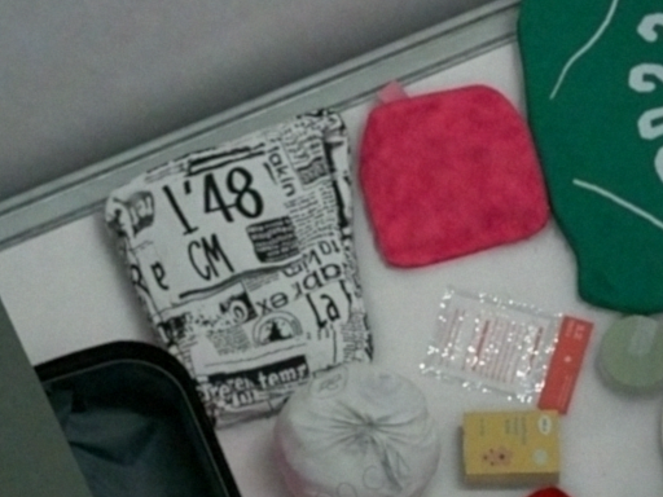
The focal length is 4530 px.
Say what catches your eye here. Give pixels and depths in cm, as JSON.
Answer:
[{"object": "small yellow box", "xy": [512, 440], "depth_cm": 442.5}, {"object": "pink folded cloth", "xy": [438, 198], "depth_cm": 454.5}, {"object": "white drawstring pouch", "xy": [381, 422], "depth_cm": 435.6}]

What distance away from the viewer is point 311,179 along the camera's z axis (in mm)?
4540

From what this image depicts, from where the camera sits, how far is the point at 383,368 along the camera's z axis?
14.302 ft

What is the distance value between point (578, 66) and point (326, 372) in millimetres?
415

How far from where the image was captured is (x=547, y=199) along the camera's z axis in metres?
4.541

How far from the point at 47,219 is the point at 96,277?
9.0 centimetres

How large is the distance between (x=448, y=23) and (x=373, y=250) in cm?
27.2

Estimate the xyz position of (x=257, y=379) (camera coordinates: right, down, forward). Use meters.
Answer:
(-0.073, 0.129, 4.460)

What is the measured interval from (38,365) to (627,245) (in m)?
0.606

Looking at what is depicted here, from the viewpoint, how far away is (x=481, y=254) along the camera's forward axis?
454.1 cm

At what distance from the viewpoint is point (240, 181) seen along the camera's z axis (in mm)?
4532

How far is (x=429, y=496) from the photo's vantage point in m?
4.438

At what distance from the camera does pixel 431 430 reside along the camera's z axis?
14.393 ft

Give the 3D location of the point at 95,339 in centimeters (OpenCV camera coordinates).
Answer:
(-23.5, 9.1, 451.1)

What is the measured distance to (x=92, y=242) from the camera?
14.940ft
